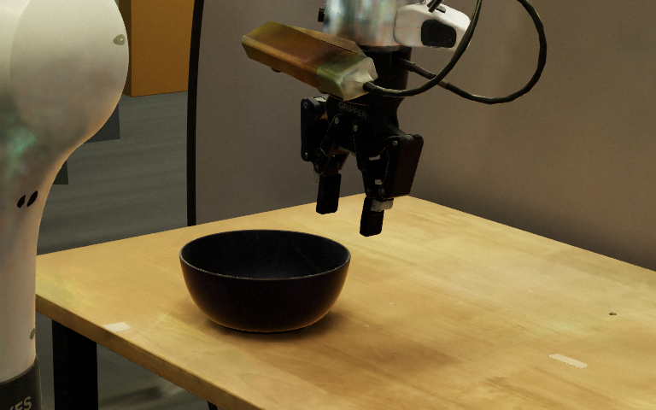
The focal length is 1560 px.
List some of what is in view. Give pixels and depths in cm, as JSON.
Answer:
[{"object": "black bowl", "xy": [261, 277], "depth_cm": 163.6}]

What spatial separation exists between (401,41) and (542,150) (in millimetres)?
575

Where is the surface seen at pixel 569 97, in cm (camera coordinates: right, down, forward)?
(28.2, -12.5, 183.2)

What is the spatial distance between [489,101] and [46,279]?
1.986ft

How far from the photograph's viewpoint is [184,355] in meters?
1.464

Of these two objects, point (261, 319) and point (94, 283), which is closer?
point (261, 319)

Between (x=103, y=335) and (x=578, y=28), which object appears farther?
(x=578, y=28)

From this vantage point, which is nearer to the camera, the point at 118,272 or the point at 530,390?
the point at 530,390

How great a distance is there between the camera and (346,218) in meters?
1.944

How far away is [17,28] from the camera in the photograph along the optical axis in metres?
0.791

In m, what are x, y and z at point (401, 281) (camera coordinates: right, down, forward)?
(0.080, 0.083, 1.702)

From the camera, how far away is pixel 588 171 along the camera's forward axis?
1.835 m

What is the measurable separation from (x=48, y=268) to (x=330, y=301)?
0.360 metres

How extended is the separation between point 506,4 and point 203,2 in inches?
21.44

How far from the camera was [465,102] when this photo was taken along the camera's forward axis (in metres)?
1.952

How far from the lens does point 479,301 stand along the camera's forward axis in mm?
1644

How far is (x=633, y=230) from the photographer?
180.3 centimetres

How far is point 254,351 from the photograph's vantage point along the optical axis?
4.857ft
